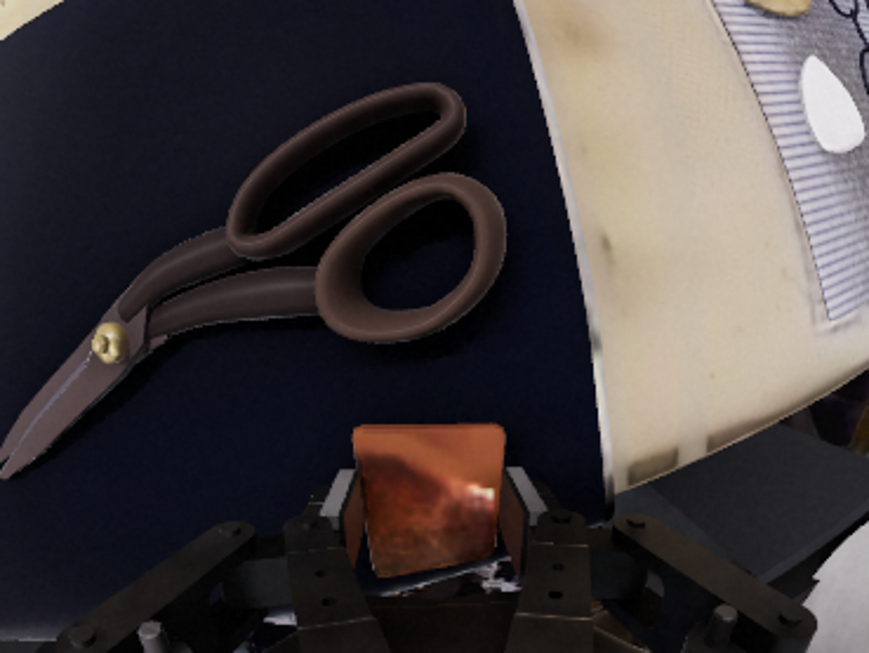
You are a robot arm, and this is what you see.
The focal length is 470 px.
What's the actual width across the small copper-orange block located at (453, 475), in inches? Maybe 1.8 inches.
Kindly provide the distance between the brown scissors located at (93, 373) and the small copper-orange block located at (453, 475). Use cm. ~14.4 centimeters
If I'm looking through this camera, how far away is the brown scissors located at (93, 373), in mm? Around 150 millimeters.
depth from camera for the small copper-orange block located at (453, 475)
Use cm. Its depth is about 14.7 centimeters.
